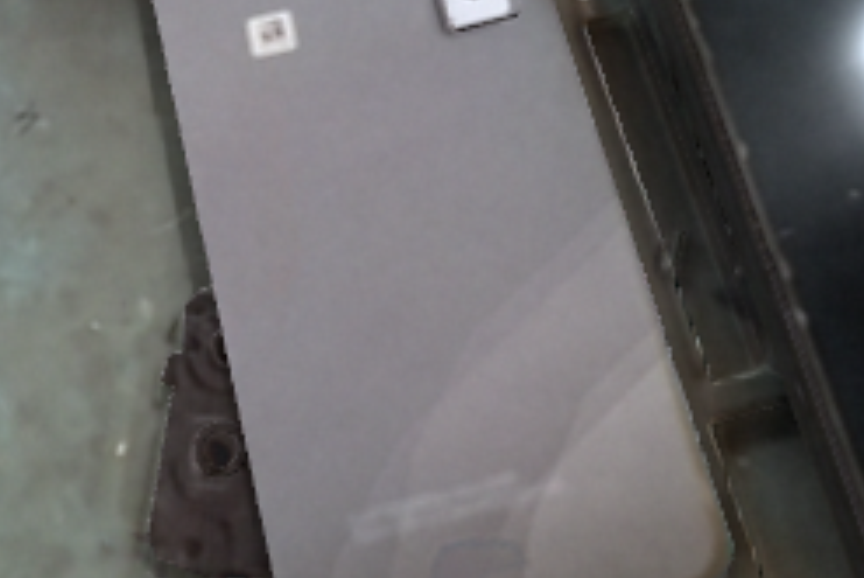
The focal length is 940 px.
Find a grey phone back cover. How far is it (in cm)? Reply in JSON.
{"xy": [536, 383], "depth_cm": 15.7}
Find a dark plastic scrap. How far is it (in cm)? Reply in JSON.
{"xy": [197, 492], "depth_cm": 15.9}
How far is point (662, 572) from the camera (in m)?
0.148
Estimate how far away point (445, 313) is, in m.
0.161
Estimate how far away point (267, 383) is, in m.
0.160
